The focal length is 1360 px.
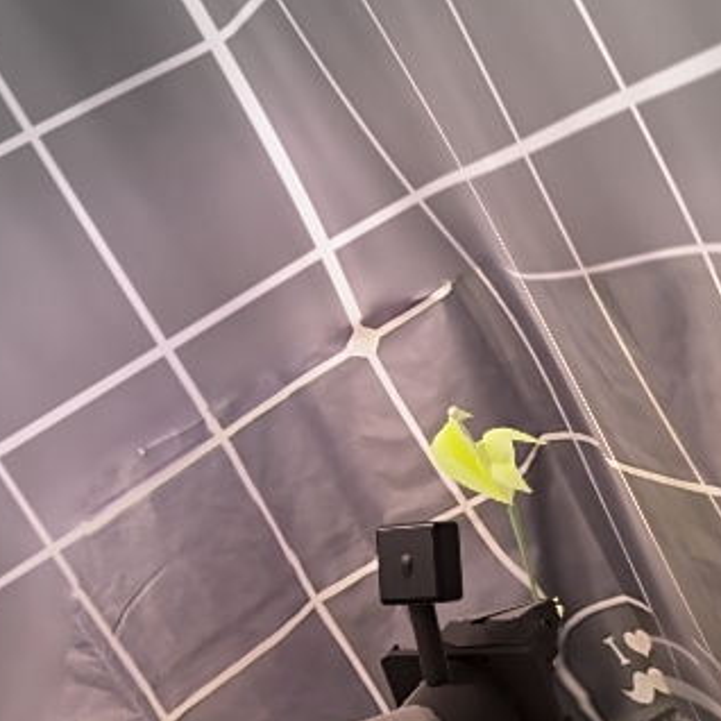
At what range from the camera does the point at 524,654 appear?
71.1 cm

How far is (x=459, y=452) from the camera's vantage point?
817 mm

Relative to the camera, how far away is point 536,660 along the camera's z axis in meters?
0.709

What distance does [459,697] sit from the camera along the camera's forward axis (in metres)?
0.711

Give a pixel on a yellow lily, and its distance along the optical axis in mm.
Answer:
(497,477), 760 mm

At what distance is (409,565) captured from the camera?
2.345 feet

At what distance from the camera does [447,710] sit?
2.303ft

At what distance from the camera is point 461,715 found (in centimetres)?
70.2
